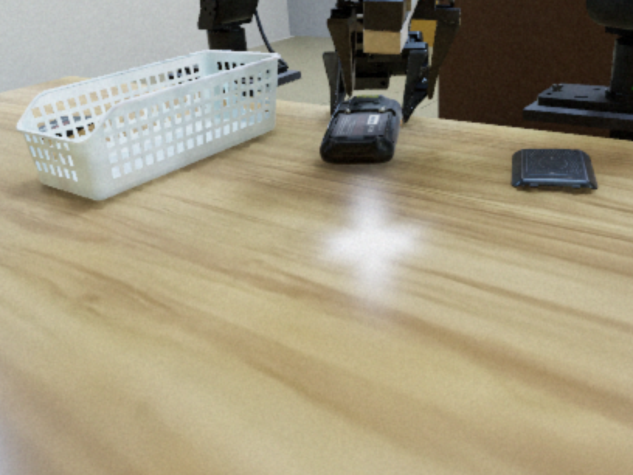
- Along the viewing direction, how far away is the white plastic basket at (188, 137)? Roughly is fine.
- 62 cm.
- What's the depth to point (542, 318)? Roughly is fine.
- 35 cm.
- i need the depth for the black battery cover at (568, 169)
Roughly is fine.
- 52 cm.
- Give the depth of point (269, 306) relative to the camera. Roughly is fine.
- 38 cm.
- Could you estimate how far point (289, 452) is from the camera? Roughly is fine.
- 28 cm.
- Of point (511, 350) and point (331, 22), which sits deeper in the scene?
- Point (331, 22).
